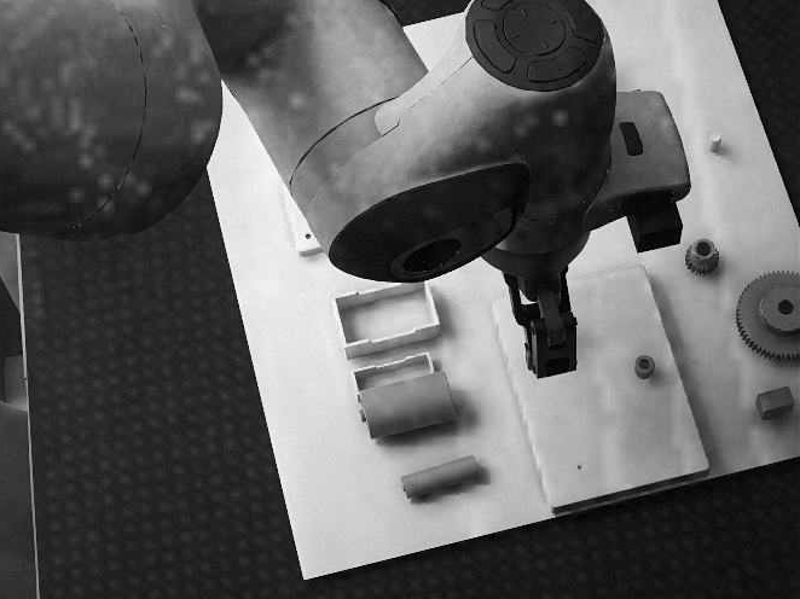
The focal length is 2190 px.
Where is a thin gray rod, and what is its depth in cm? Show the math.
Position in the image: (459, 470)
Opposite edges: (402, 488), (477, 465)
Size in pixels = sqrt((477 - 402)**2 + (488 - 465)**2) = 78 px
True size ~ 5.1 cm
Depth = focal length * true size / size in pixels = 2190 * 5.1 / 78 = 143.2 cm
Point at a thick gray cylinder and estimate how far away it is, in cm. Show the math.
Position in the image: (417, 400)
Opposite edges: (360, 416), (450, 394)
Size in pixels = sqrt((450 - 360)**2 + (416 - 394)**2) = 93 px
True size ~ 6.1 cm
Depth = focal length * true size / size in pixels = 2190 * 6.1 / 93 = 143.6 cm
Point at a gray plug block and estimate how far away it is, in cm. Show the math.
Position in the image: (775, 402)
Opposite edges: (757, 408), (793, 398)
Size in pixels = sqrt((793 - 757)**2 + (408 - 398)**2) = 37 px
True size ~ 2.3 cm
Depth = focal length * true size / size in pixels = 2190 * 2.3 / 37 = 136.1 cm
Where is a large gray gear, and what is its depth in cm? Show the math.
Position in the image: (752, 306)
Opposite edges: (767, 272), (767, 356)
Size in pixels = 356 - 272 = 84 px
True size ~ 5.9 cm
Depth = focal length * true size / size in pixels = 2190 * 5.9 / 84 = 153.8 cm
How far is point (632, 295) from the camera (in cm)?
146.6
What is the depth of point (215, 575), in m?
1.428
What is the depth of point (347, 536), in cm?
142.5
